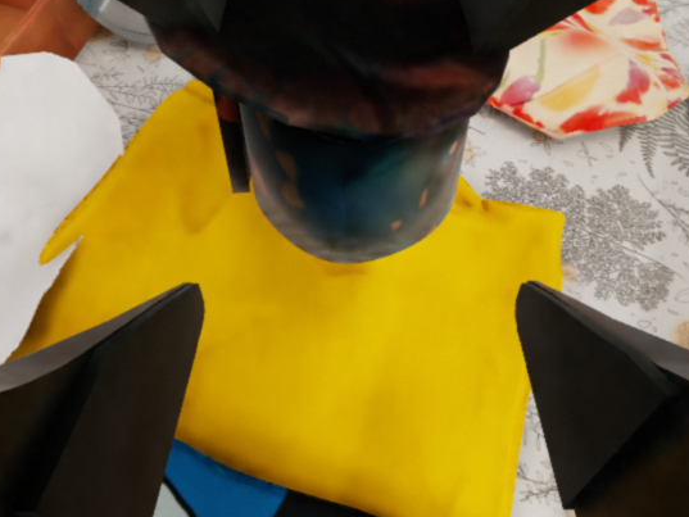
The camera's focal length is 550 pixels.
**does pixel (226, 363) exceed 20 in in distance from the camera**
No.

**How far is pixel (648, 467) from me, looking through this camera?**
Approx. 92 mm.

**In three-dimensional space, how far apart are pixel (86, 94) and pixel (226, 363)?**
Approx. 165 mm.

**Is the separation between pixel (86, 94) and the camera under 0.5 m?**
Yes.

